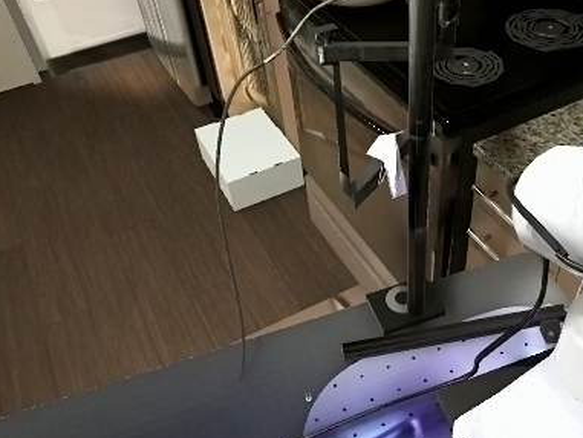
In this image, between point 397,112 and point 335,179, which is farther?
point 335,179

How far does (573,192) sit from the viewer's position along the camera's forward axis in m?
0.445

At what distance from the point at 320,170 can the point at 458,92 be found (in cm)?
73.2

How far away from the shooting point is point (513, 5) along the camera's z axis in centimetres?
138.4

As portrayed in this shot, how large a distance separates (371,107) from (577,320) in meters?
0.858

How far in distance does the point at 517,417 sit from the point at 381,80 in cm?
78.6

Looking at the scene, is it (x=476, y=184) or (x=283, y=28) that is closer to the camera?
(x=476, y=184)

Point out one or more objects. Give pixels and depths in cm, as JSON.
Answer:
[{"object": "napkin", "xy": [394, 167], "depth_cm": 62.7}]

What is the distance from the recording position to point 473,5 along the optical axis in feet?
4.608

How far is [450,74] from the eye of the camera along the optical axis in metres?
1.194

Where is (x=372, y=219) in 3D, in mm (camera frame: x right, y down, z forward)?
(214, 2, 1598)

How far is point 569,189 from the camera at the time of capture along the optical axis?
1.481 ft

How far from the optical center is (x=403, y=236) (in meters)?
1.451

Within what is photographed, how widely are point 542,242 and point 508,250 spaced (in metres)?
0.725

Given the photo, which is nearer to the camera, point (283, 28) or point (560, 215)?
point (560, 215)

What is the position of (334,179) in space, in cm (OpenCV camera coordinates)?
(12.6, -11.1, 176.0)

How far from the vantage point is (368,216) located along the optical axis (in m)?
1.621

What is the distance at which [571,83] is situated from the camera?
116.2 centimetres
